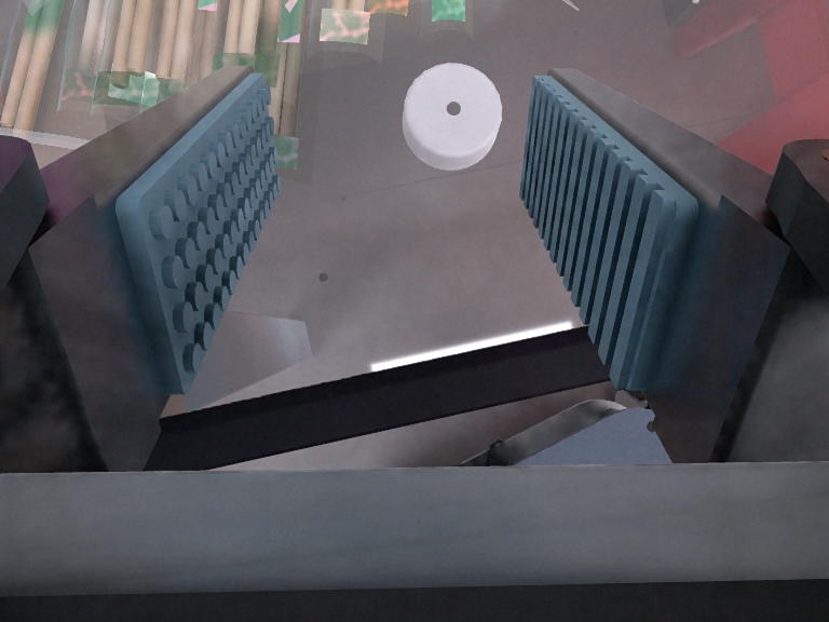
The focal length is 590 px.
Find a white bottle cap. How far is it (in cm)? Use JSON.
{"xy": [448, 82], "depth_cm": 17.7}
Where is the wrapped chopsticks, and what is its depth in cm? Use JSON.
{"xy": [288, 72], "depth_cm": 17.9}
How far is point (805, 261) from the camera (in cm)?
3.7
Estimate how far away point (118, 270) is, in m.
0.05
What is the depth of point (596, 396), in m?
0.98
